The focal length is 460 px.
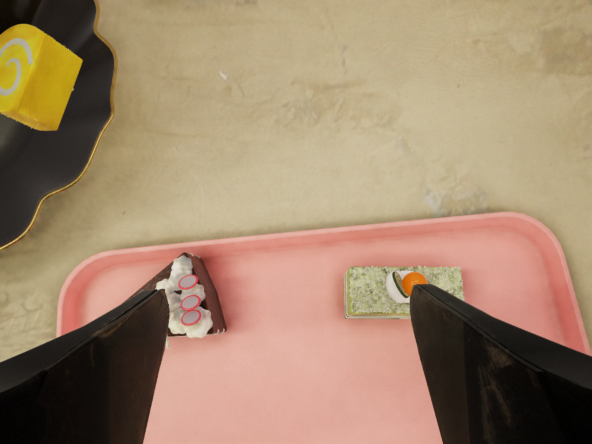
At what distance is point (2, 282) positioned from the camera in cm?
29.1

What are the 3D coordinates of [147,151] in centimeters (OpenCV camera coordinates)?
(-10.2, -4.8, 31.8)

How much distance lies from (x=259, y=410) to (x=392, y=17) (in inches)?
11.56

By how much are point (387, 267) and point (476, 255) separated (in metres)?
0.072

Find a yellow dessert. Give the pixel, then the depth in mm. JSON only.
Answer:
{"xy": [25, 59], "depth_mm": 280}

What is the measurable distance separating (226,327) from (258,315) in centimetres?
2.1

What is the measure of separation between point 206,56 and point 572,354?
1.040 ft

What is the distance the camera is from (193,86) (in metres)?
0.333

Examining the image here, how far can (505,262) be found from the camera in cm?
29.4

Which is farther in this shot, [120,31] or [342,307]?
[120,31]

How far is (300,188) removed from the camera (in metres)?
0.312

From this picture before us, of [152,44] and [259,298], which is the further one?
[152,44]

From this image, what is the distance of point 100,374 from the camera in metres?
0.103

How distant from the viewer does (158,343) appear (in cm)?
13.9

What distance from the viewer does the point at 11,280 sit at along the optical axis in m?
0.292

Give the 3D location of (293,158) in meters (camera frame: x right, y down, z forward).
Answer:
(-0.002, -0.043, 0.318)

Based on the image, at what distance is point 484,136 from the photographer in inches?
12.77

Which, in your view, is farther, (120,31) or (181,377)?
(120,31)
